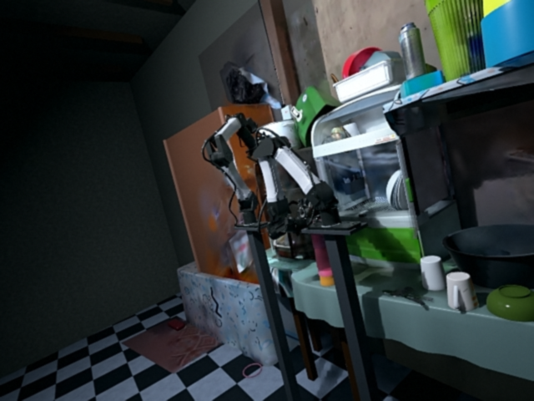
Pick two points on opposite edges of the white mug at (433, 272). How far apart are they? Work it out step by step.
True size: about 12.1 cm
Edges: (432, 255), (435, 290)
Size in pixels = sqrt((435 - 432)^2 + (290 - 255)^2) = 35 px
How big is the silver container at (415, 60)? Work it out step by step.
True size: about 17.0 cm
Edges: (407, 26), (417, 76)
Size in pixels = sqrt((417 - 407)^2 + (76 - 26)^2) = 51 px
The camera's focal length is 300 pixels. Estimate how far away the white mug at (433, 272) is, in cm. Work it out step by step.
Distance from the camera = focal length * true size / size in pixels = 300 * 12.1 / 35 = 103.7 cm
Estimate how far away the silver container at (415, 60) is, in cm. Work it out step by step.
Distance from the camera = focal length * true size / size in pixels = 300 * 17.0 / 51 = 100.0 cm
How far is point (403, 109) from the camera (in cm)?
113.2
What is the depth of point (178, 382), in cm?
224.0
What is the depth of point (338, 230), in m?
0.971
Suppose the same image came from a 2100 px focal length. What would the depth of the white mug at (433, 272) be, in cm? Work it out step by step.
Distance from the camera = focal length * true size / size in pixels = 2100 * 12.1 / 35 = 726.0 cm
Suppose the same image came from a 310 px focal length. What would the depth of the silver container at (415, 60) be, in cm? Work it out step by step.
Distance from the camera = focal length * true size / size in pixels = 310 * 17.0 / 51 = 103.3 cm
